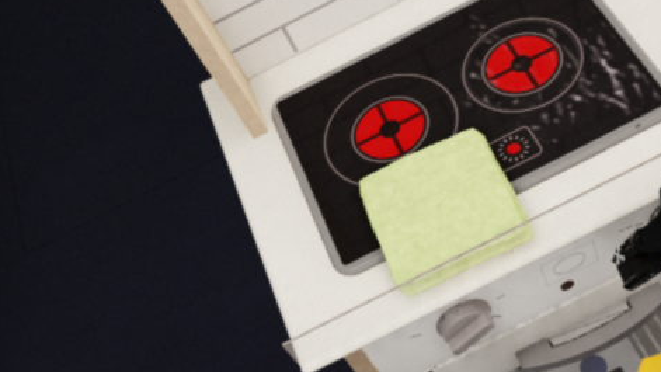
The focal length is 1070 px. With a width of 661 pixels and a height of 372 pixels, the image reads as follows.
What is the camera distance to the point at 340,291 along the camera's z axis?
2.619 feet

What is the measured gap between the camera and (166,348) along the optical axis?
4.839 feet

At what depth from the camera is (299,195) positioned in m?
0.863

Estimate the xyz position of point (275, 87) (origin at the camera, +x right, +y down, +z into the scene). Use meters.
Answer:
(-0.048, -0.087, 0.941)

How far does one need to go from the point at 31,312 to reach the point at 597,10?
104.2 centimetres

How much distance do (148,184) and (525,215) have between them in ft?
3.237

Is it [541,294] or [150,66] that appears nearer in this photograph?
[541,294]

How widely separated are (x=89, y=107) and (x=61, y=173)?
134 millimetres

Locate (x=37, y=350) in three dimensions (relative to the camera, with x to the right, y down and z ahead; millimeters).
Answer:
(-422, 236, 1551)

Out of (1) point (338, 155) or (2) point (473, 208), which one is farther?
(1) point (338, 155)

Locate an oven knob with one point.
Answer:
(475, 324)

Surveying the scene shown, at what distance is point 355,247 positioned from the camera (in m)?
0.809

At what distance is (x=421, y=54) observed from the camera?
0.897m

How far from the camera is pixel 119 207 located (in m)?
1.655

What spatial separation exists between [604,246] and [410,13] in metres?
0.276

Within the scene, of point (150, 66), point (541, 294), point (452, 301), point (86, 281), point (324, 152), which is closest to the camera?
point (452, 301)

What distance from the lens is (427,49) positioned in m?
0.898

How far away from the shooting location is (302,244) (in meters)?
0.834
